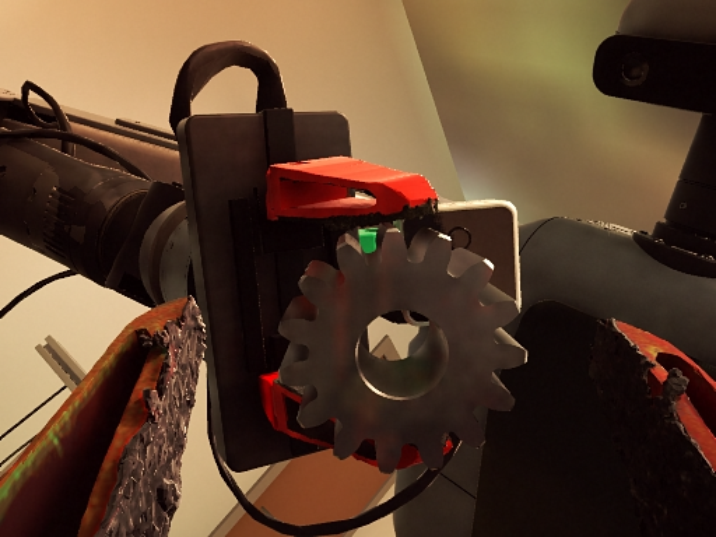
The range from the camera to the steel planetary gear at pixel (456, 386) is 11 cm.
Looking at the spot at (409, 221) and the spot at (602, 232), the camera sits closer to the spot at (409, 221).
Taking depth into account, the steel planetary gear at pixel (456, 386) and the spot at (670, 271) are 33 cm apart.
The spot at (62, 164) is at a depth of 35 cm.
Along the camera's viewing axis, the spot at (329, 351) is 11 cm out.
